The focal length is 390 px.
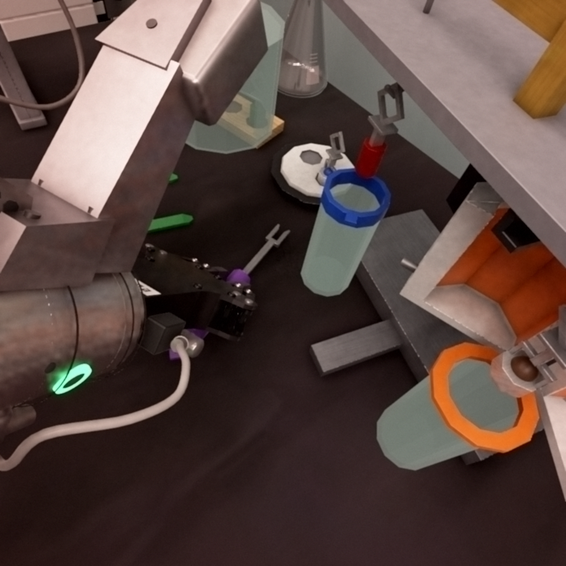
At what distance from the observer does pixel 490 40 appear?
17.3cm

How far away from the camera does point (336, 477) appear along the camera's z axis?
0.27 metres

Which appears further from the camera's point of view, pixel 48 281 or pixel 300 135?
pixel 300 135

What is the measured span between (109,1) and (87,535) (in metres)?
1.60

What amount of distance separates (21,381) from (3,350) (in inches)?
0.57

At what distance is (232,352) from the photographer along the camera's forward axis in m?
0.32

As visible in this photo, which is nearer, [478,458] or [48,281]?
[48,281]

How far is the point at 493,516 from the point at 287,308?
21.4cm

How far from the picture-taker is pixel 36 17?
1.13 meters

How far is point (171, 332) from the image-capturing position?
177 mm

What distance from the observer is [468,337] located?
0.32 metres

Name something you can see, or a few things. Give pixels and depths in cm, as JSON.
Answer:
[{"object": "transparent tube", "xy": [478, 418], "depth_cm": 24.1}, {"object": "small container", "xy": [520, 375], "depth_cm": 17.6}, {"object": "fork", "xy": [237, 277], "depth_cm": 31.8}, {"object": "red weight", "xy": [376, 144], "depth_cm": 23.9}, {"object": "cup", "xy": [336, 219], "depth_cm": 27.4}]

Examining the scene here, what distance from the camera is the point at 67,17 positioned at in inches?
9.18

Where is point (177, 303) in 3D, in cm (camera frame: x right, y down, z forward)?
(-5.5, 1.1, 20.1)

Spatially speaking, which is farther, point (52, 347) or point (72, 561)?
point (72, 561)

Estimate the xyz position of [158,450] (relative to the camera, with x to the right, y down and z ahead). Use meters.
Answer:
(-0.086, 0.116, 0.269)

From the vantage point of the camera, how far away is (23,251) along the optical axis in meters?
0.11

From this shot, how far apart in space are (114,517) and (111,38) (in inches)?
10.34
